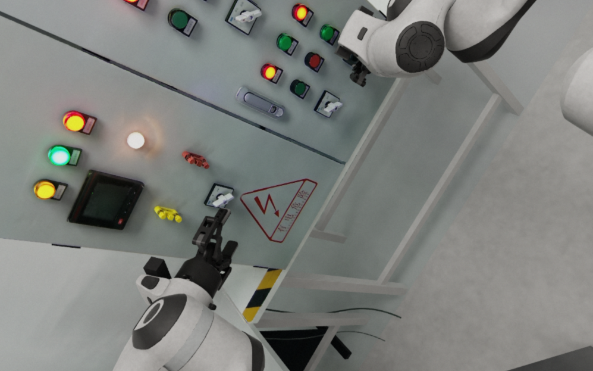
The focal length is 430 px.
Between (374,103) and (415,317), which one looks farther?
(415,317)

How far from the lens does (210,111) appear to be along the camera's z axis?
80.8 centimetres

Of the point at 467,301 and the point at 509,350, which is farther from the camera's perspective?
the point at 467,301

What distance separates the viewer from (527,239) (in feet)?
5.54

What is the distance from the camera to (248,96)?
32.78 inches

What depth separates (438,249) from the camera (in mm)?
1920

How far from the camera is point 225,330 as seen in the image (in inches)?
23.33

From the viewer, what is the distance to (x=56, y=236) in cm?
74.8

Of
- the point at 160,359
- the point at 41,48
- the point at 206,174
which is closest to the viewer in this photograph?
the point at 160,359

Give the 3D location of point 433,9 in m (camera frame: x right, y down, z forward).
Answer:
(0.193, -0.246, 0.600)

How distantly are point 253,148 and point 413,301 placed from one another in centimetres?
134.8

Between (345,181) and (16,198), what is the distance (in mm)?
1526

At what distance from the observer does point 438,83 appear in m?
2.10

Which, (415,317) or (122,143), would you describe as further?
(415,317)

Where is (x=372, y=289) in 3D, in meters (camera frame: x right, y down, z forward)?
(0.310, 0.428, 1.764)

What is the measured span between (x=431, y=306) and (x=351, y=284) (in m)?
0.47

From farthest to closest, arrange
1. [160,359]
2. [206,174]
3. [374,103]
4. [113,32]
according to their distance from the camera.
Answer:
1. [374,103]
2. [206,174]
3. [113,32]
4. [160,359]

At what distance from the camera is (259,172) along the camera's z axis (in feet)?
3.13

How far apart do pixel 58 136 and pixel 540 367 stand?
1.06 metres

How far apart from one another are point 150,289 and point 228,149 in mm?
315

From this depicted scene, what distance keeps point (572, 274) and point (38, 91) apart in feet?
5.69

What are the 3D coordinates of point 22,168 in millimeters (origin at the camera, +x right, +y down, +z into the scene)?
(-422, -26, 664)

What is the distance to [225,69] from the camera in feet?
2.58
